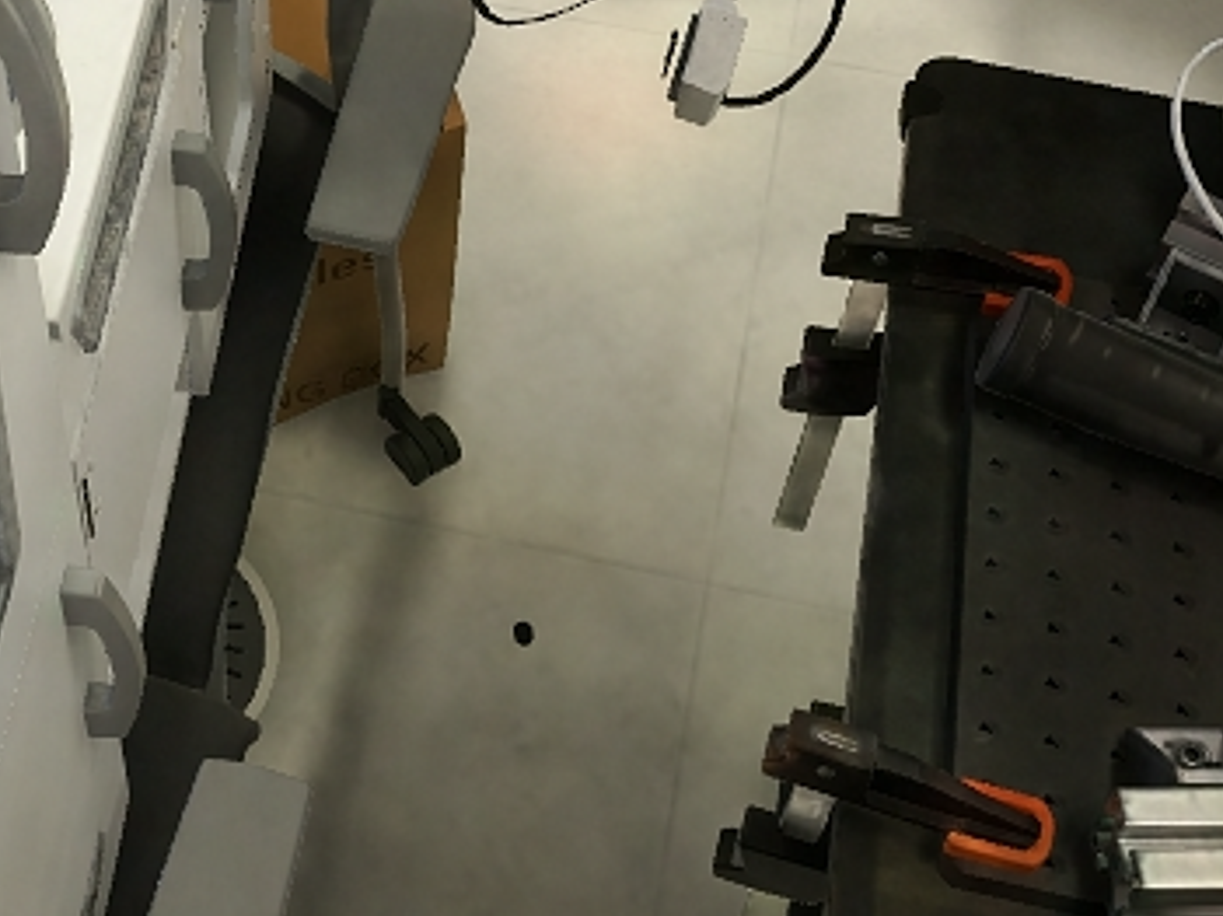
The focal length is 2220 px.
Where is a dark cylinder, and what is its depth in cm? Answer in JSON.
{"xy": [1126, 400], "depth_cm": 93.2}
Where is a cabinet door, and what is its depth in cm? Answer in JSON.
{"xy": [78, 753], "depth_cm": 97.7}
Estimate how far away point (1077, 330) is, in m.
0.945
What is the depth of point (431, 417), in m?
1.842
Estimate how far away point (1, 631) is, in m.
0.806
